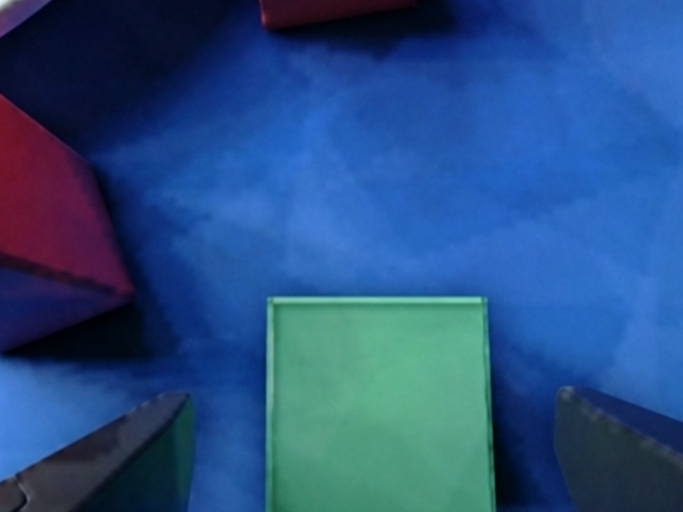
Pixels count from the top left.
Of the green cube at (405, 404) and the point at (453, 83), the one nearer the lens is the green cube at (405, 404).
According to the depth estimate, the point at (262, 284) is 13.4 cm from the camera.
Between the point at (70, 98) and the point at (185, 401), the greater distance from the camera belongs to the point at (70, 98).
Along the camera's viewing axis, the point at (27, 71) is 13.9 cm out.
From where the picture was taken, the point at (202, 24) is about 14.1 cm away.
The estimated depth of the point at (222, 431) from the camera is 13.0 cm.
